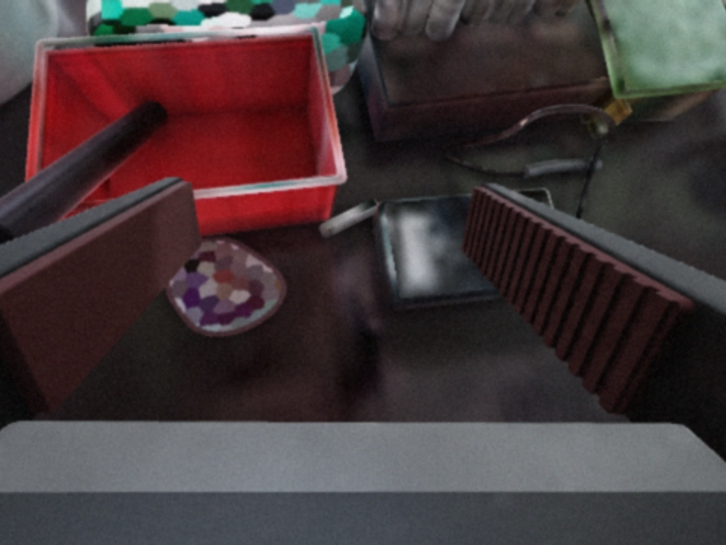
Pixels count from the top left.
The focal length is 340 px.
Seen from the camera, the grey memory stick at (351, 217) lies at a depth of 0.203 metres.
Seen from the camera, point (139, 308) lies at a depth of 0.072 metres.
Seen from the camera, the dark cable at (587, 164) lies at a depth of 0.244 metres.
